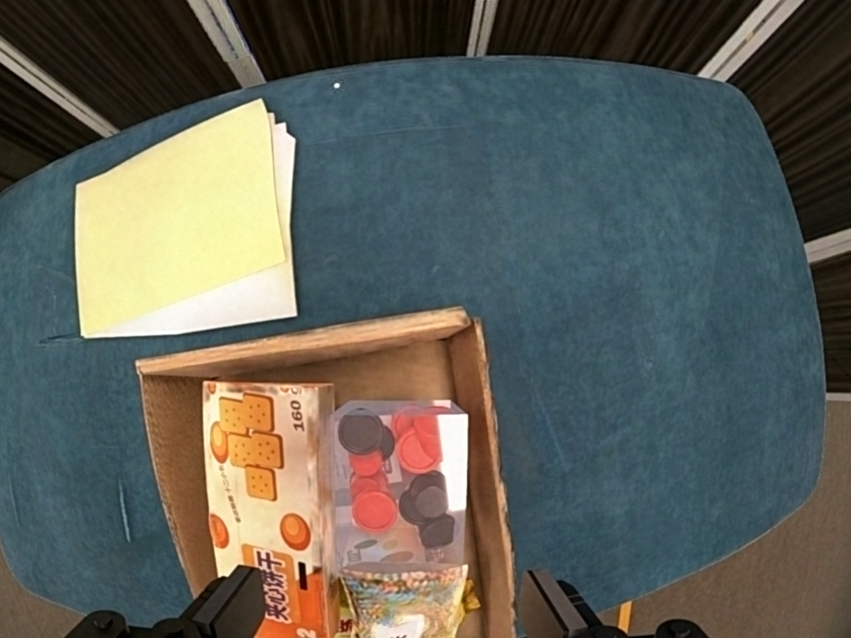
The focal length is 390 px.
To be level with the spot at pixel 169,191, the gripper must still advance 25 cm.
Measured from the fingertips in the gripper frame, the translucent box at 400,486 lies 0 cm to the right, 0 cm up and 10 cm forward.
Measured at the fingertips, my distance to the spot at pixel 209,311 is 34 cm.
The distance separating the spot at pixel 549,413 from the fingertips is 30 cm.
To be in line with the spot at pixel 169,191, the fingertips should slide 27 cm to the left.
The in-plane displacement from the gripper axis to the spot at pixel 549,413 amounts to 15 cm to the right and 2 cm up.
